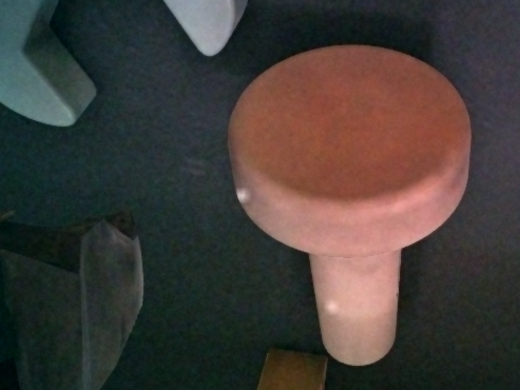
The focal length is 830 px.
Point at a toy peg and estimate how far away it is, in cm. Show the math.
Location: (359, 196)
Endpoints: (278, 240), (470, 128)
Size in the image = √((470 − 278)² + (240 − 128)²) = 222 px
Actual size ≈ 3.0 cm
Distance from the camera = focal length × actual size / size in the image = 830 × 3.0 / 222 = 11.2 cm
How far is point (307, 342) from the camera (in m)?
0.166
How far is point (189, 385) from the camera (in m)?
0.177
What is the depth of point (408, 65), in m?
0.120
